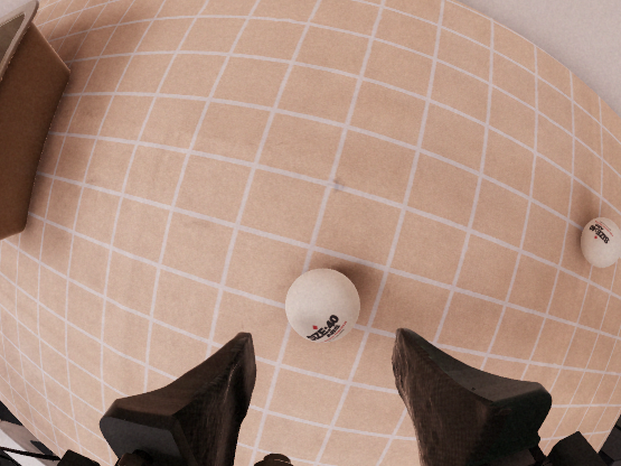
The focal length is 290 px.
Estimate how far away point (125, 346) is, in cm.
17.7
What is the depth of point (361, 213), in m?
0.17
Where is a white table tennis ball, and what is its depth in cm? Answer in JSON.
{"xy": [328, 309], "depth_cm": 13.3}
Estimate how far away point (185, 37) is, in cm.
16.2
